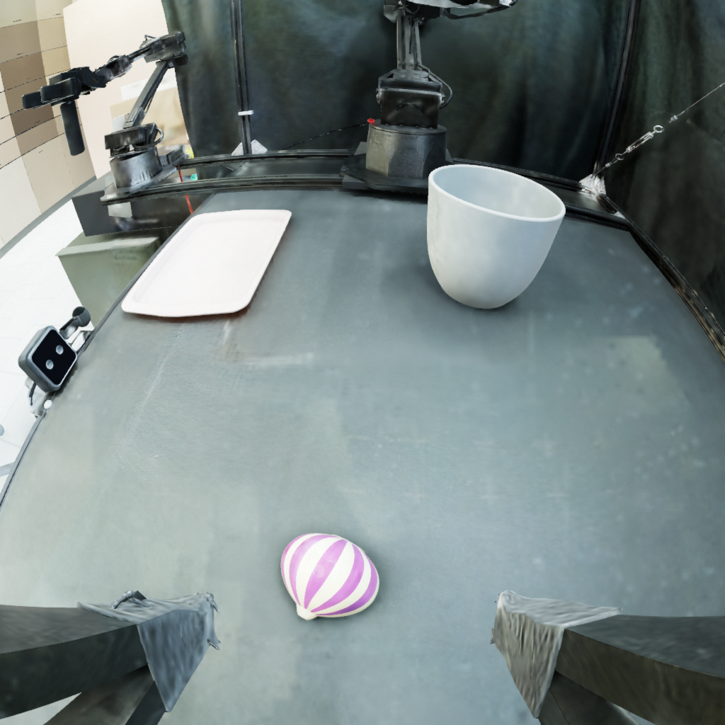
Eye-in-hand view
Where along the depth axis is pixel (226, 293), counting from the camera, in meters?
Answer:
about 0.346 m
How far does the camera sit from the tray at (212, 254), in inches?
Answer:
about 15.7 in
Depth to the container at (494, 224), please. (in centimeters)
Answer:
about 25.0 cm
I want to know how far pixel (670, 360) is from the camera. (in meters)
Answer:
about 0.300 m
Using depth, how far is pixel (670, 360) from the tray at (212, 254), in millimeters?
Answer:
about 535 mm
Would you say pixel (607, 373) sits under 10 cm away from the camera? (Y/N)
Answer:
N
